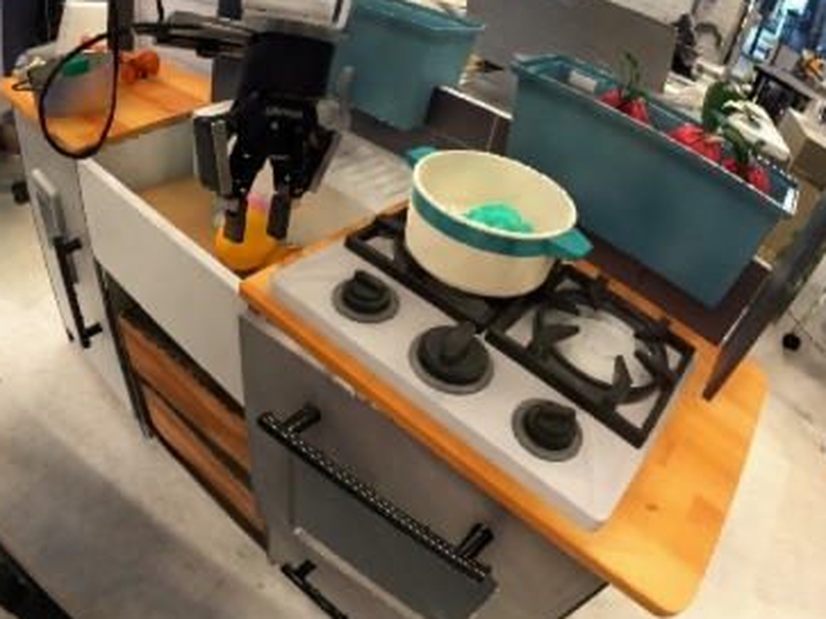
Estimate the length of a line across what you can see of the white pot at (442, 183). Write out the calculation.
Real span ≈ 12.2 cm
Opposite edges: (407, 221), (575, 221)
Apparent span = 575 − 407 = 168 px
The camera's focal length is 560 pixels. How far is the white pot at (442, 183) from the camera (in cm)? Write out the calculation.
Depth = focal length × real span / apparent span = 560 × 12.2 / 168 = 40.7 cm
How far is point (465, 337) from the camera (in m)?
0.36
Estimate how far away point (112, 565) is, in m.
0.77
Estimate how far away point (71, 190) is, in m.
0.59
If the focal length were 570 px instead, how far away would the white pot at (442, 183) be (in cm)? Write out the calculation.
Depth = focal length × real span / apparent span = 570 × 12.2 / 168 = 41.4 cm
